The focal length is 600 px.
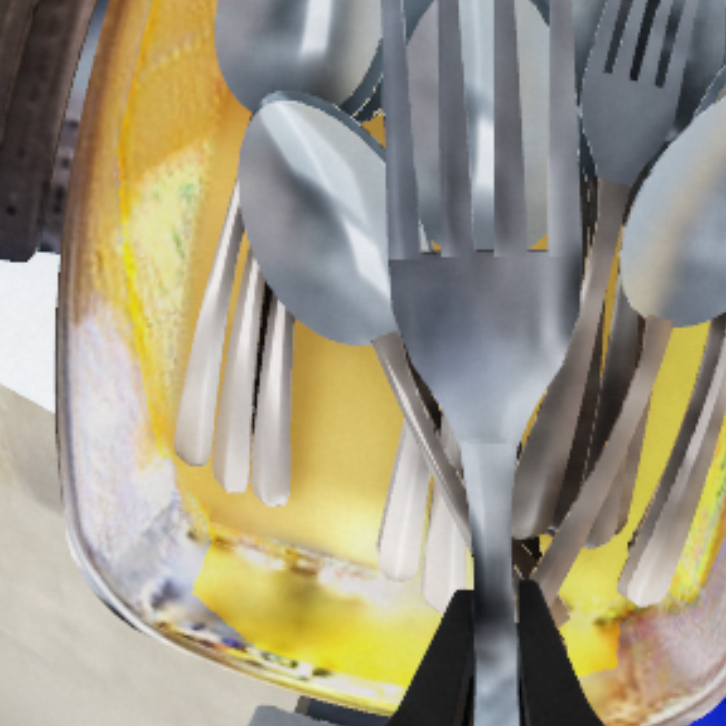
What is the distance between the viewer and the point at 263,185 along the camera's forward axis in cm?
14.7

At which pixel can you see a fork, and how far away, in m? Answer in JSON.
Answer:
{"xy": [518, 321], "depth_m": 0.080}

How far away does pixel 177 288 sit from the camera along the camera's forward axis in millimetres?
188

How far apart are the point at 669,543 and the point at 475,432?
0.414 feet

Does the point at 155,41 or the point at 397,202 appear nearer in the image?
the point at 397,202

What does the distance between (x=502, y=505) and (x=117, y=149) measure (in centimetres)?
12.7

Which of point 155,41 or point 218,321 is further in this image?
point 218,321

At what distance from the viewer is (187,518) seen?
0.220 meters

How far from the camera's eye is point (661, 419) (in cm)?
16.9

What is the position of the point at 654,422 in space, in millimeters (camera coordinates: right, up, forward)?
(88, -22, 170)

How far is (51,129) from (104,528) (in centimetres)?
12.3

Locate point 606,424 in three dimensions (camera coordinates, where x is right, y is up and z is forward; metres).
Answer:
(0.066, -0.019, 0.157)

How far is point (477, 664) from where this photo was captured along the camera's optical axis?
10.6 cm

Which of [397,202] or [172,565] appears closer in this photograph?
[397,202]

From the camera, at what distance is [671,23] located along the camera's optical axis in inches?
4.75

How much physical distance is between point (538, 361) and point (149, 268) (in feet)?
0.427

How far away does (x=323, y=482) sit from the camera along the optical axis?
202 millimetres

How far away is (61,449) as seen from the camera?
171mm
